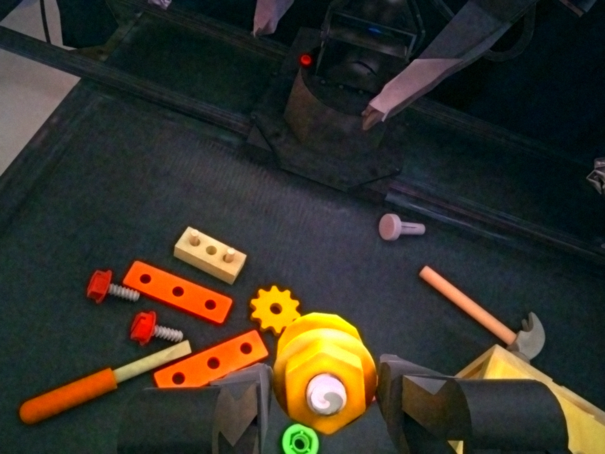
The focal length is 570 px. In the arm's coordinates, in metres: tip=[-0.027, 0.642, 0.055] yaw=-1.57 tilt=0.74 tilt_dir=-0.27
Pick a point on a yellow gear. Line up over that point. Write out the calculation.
Yellow gear: pixel (265, 317)
Going straight down, the gripper lands at: (317, 383)
Gap right in the image ≈ 0.040 m (as if seen from straight overhead; perspective puts the point's pixel left of the landing spot)
Gap up in the image ≈ 0.192 m
Image right, in the arm's axes = (cos(yaw), sin(yaw)) = (cos(-1.57), sin(-1.57)) = (0.001, -1.000)
Image up, in the arm's axes = (-sin(yaw), cos(yaw)) = (1.000, 0.001)
Move = gap right * image right + gap up * image up = 0.040 * (0.001, -1.000) + 0.192 * (1.000, 0.001) = (0.192, -0.040) m
Target = tip + move = (-0.027, 0.642) + (0.192, -0.040) = (0.165, 0.602) m
Distance to move = sqrt(0.192^2 + (-0.040)^2) = 0.196 m
Lined up before moving (within 0.02 m)? 0.196 >= 0.02, so no
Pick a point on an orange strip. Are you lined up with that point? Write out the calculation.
Orange strip: pixel (197, 363)
Going straight down, the gripper lands at: (317, 383)
Gap right in the image ≈ -0.024 m
Gap up in the image ≈ 0.136 m
Image right, in the arm's axes = (cos(yaw), sin(yaw)) = (cos(-1.57), sin(-1.57)) = (0.001, -1.000)
Image up, in the arm's axes = (-sin(yaw), cos(yaw)) = (1.000, 0.001)
Move = gap right * image right + gap up * image up = -0.024 * (0.001, -1.000) + 0.136 * (1.000, 0.001) = (0.136, 0.024) m
Target = tip + move = (-0.027, 0.642) + (0.136, 0.024) = (0.109, 0.666) m
Distance to move = sqrt(0.136^2 + 0.024^2) = 0.138 m
Lined up (within 0.02 m)? 0.138 >= 0.02, so no
